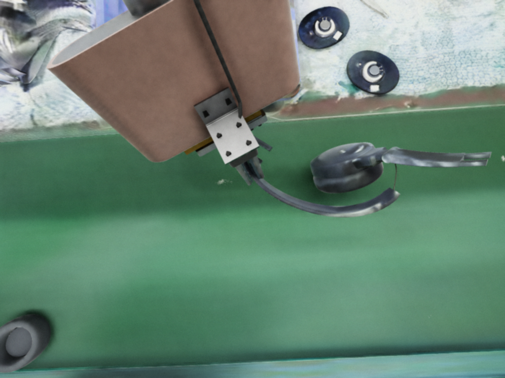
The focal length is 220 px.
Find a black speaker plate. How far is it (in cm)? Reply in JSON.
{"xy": [368, 67], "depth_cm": 40.5}
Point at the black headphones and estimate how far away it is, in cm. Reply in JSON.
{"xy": [353, 162], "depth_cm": 28.4}
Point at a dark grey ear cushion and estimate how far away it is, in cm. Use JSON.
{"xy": [28, 334], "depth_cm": 39.4}
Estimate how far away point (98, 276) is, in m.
0.41
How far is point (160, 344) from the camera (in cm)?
39.3
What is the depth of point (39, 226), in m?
0.41
